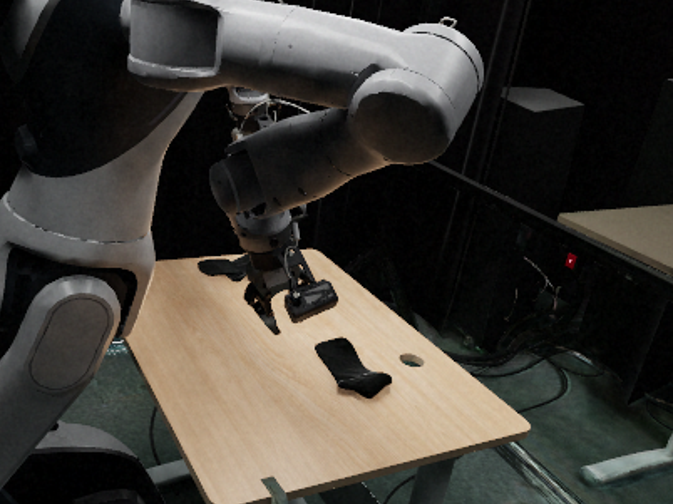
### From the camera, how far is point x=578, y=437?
2.37 m.

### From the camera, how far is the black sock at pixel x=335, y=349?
1.36 m.

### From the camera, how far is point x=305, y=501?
1.86 m.

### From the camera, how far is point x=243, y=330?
1.38 m.

